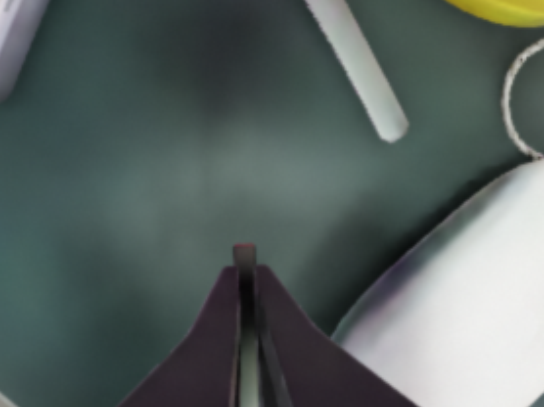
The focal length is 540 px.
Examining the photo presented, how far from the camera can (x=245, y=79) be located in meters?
0.156

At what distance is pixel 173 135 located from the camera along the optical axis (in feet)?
0.513

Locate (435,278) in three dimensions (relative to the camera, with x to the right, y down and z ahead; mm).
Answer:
(45, 21, 143)

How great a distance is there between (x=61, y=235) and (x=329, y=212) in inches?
3.22

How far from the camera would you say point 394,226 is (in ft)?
0.540

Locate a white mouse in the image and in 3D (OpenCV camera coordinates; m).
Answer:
[539, 300], at (0.077, 0.029, 0.142)

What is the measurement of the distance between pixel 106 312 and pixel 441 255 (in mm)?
101

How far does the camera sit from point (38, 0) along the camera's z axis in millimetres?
140

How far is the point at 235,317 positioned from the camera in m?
0.090

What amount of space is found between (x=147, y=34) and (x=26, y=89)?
4.2cm

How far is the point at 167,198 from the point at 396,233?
7.0cm

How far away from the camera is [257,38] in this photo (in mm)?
155

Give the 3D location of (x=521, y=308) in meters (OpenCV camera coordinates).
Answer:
(0.071, 0.031, 0.141)

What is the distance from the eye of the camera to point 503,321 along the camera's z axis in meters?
0.141

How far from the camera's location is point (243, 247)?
11.9 centimetres
